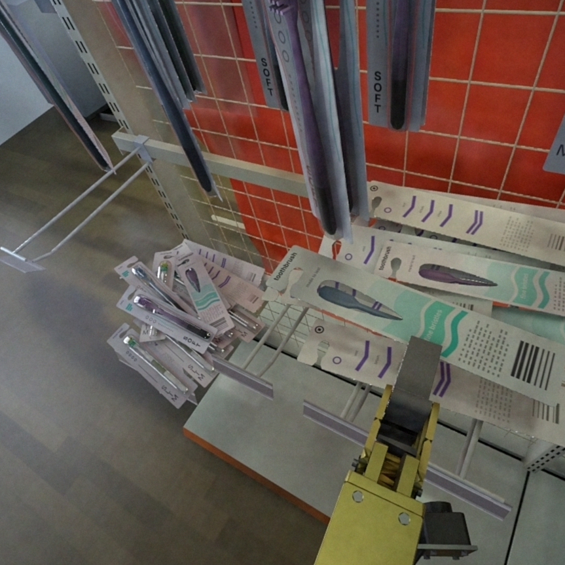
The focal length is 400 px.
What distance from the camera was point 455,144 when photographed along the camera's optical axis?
52.1 cm

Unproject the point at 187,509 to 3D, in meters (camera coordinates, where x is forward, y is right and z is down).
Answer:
(1.189, -0.288, 0.688)

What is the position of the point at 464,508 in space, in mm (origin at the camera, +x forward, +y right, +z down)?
(947, 445, 552)

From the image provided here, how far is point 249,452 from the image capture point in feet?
3.693

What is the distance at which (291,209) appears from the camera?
2.650 ft

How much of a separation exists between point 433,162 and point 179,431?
1176 millimetres

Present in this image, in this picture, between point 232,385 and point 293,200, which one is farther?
point 232,385

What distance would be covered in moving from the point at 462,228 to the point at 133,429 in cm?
132.1

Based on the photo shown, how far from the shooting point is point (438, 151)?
1.776ft

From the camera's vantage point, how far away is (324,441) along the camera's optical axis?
1.104m

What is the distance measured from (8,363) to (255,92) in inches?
64.22

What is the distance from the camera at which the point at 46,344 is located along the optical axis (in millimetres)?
1686

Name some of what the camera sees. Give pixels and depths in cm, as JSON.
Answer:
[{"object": "toothbrush packet", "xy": [306, 35], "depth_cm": 19.7}, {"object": "pack", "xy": [405, 24], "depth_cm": 31.1}, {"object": "display hook label holder", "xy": [33, 266], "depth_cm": 58.5}]

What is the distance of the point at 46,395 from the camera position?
1530 millimetres

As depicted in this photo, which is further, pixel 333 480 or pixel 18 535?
pixel 18 535

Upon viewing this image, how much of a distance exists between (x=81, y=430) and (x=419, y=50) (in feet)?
5.056

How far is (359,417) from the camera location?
112.7 centimetres

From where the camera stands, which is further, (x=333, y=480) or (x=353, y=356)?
(x=333, y=480)
